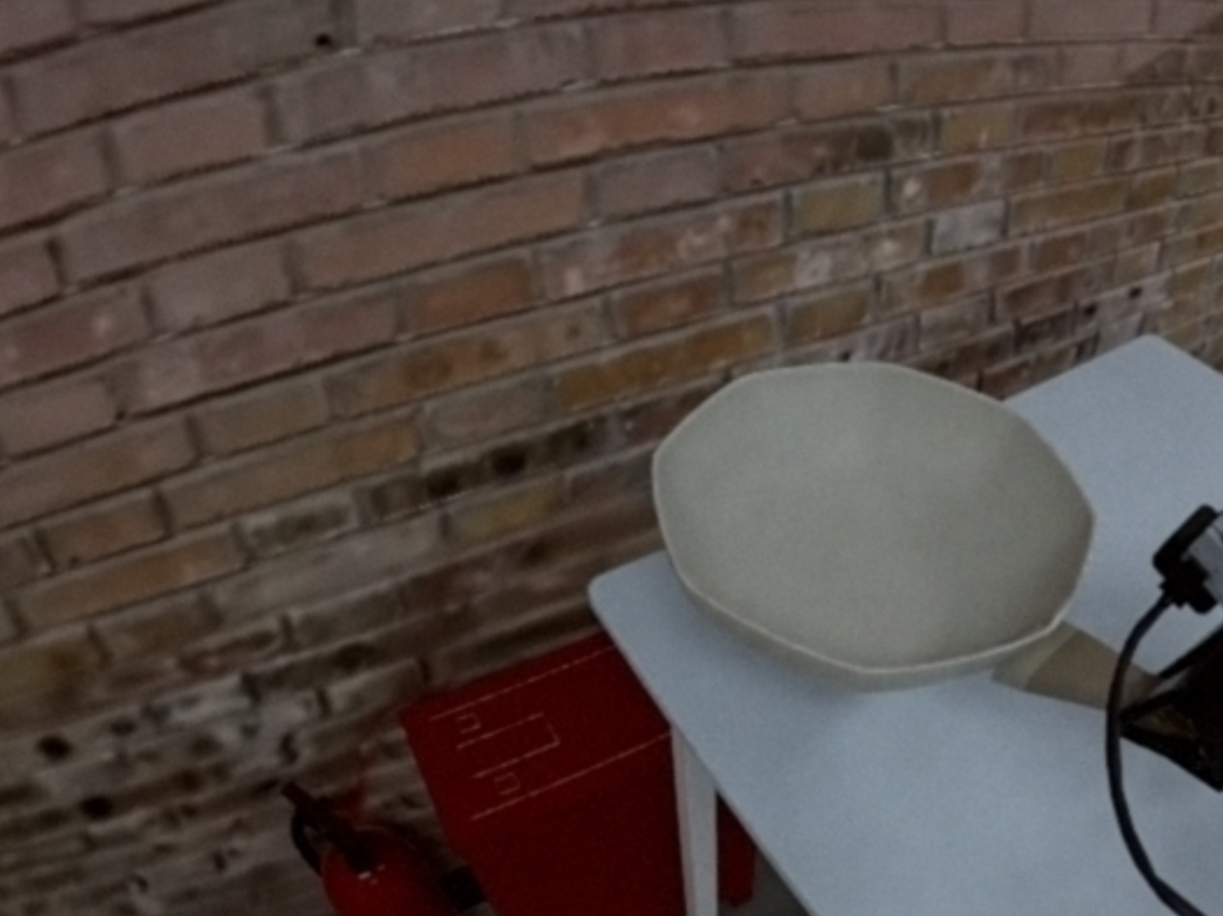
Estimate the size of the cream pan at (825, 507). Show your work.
True size ≈ 30.4 cm
Edge pixels: (656, 512), (1093, 544)
Size in the image = sqrt((1093 - 656)^2 + (544 - 512)^2) = 438 px
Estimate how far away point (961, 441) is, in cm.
68.9
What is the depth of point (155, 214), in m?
0.522
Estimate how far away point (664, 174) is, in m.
0.720
